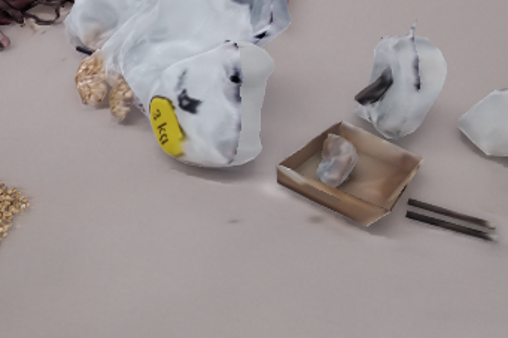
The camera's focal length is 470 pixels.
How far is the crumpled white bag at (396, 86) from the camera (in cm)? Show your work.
Actual size ≈ 16.3 cm
Opposite edges: (374, 124), (427, 37)
Size in pixels = √((427 − 374)² + (124 − 37)²) = 102 px
Depth = focal length × actual size ÷ size in pixels = 470 × 16.3 ÷ 102 = 75.1 cm
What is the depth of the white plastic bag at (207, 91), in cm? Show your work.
Actual size ≈ 17.9 cm
Opposite edges: (196, 165), (214, 49)
Size in pixels = √((214 − 196)² + (165 − 49)²) = 117 px
Depth = focal length × actual size ÷ size in pixels = 470 × 17.9 ÷ 117 = 71.9 cm
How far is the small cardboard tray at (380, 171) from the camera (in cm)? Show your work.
Actual size ≈ 16.3 cm
Opposite edges: (300, 147), (400, 195)
Size in pixels = √((400 − 300)² + (195 − 147)²) = 111 px
Depth = focal length × actual size ÷ size in pixels = 470 × 16.3 ÷ 111 = 69.0 cm
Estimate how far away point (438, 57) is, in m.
0.73
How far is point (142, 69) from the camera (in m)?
0.77
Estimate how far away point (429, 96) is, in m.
0.75
